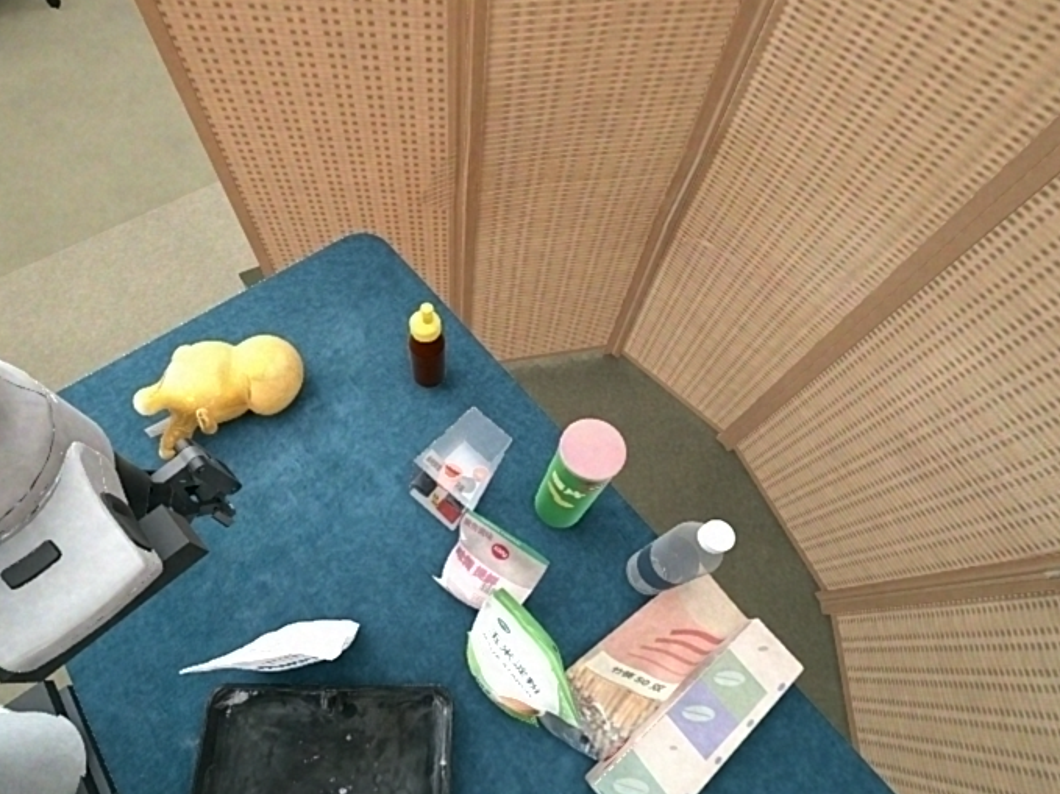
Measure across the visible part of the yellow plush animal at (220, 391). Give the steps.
Physical span ~ 11.2 cm
Edges: (200, 343), (232, 418)
Span in pixels = sqrt((232 - 200)**2 + (418 - 343)**2) = 82 px
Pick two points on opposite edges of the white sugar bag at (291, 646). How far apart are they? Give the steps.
Physical span ~ 18.4 cm
Edges: (179, 673), (355, 631)
Span in pixels = sqrt((355 - 179)**2 + (673 - 631)**2) = 181 px
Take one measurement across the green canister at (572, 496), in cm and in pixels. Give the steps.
Physical span ~ 6.3 cm
Edges: (543, 480), (588, 505)
Span in pixels = sqrt((588 - 543)**2 + (505 - 480)**2) = 51 px
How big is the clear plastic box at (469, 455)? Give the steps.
Physical span ~ 15.2 cm
Edges: (425, 506), (496, 425)
Span in pixels = sqrt((496 - 425)**2 + (506 - 425)**2) = 108 px
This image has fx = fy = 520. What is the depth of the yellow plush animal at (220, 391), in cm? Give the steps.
Depth = focal length * physical span / span in pixels = 520 * 11.2 / 82 = 71.0 cm
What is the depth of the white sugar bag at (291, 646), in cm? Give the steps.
Depth = focal length * physical span / span in pixels = 520 * 18.4 / 181 = 52.9 cm
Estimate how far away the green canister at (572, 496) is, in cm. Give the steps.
Depth = focal length * physical span / span in pixels = 520 * 6.3 / 51 = 64.2 cm
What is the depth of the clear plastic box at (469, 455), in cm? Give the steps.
Depth = focal length * physical span / span in pixels = 520 * 15.2 / 108 = 73.2 cm
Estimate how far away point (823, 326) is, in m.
1.141
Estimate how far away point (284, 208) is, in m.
1.102
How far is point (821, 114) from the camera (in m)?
0.897
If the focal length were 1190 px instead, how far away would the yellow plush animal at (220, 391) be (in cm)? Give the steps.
Depth = focal length * physical span / span in pixels = 1190 * 11.2 / 82 = 162.5 cm
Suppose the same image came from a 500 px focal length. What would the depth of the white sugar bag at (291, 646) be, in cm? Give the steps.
Depth = focal length * physical span / span in pixels = 500 * 18.4 / 181 = 50.8 cm
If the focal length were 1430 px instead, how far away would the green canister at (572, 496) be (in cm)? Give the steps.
Depth = focal length * physical span / span in pixels = 1430 * 6.3 / 51 = 176.6 cm
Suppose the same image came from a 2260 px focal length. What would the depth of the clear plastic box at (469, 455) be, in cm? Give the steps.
Depth = focal length * physical span / span in pixels = 2260 * 15.2 / 108 = 318.1 cm
